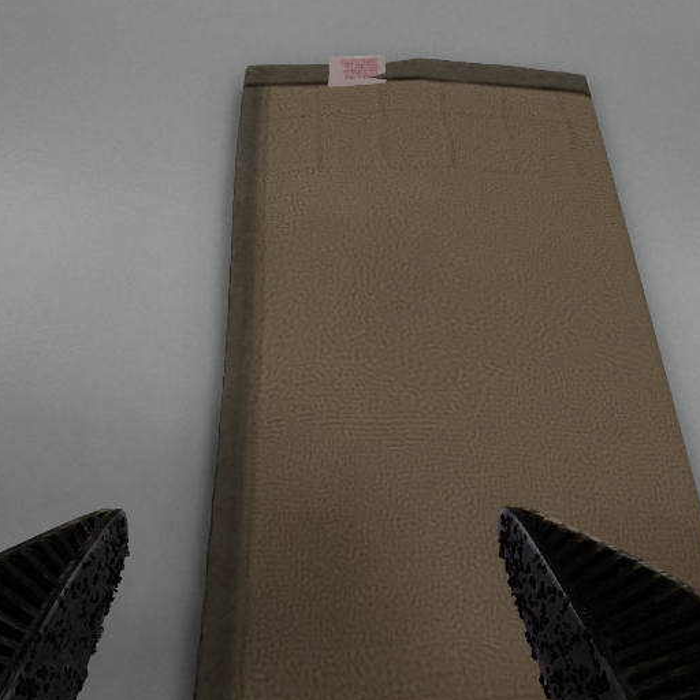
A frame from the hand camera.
Measured from the camera, the point at (x=390, y=606) is 25 centimetres away.
The distance of the point at (x=268, y=577) from the point at (x=276, y=276) is about 12 centimetres.
From the camera's viewpoint, the farther of the point at (x=632, y=213) and the point at (x=592, y=650) is the point at (x=632, y=213).
The image puts the point at (x=268, y=577) at a depth of 25 centimetres.
